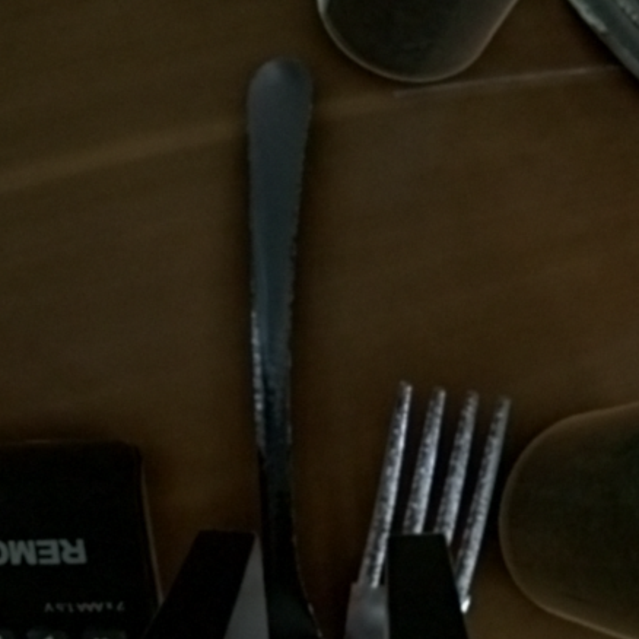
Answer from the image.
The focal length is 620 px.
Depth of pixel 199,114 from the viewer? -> Estimated at 128 mm.
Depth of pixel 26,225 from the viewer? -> Estimated at 118 mm.
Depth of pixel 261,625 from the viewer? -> Estimated at 70 mm.
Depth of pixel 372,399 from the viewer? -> Estimated at 119 mm.
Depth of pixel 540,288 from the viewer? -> Estimated at 129 mm.
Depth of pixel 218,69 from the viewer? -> Estimated at 130 mm.
